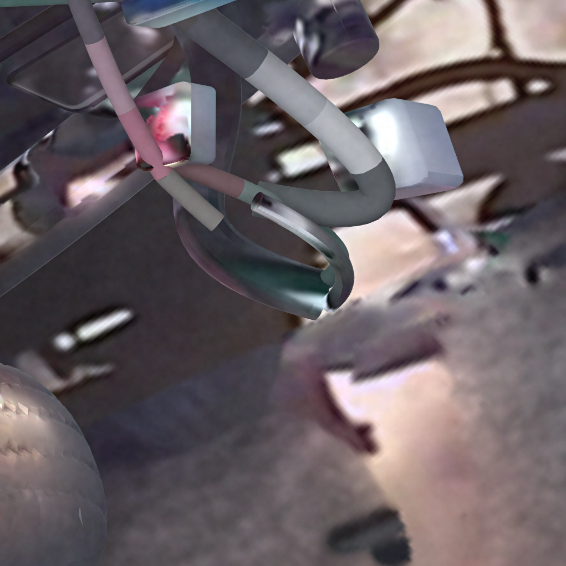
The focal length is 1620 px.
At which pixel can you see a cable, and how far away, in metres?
(99, 54), 0.732 metres

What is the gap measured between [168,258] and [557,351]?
295 millimetres

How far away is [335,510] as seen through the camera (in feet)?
3.750

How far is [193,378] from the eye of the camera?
3.836 ft

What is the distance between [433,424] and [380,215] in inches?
15.50

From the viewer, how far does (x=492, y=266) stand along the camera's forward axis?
1.212m

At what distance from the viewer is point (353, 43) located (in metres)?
0.916

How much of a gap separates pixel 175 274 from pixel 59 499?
37.7 cm

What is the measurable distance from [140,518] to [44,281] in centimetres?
18.9

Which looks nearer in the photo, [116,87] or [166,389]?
[116,87]

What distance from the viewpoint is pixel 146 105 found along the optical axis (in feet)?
2.528

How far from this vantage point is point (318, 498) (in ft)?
3.758

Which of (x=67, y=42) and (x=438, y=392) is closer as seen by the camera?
(x=67, y=42)

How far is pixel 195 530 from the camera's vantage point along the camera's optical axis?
1133 millimetres

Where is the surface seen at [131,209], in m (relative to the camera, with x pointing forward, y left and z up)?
(1.209, 0.113, 0.055)

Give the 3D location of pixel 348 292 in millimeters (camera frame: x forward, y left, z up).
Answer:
(842, -34, -5)

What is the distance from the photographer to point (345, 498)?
114.6 cm

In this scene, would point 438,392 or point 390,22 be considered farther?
point 390,22
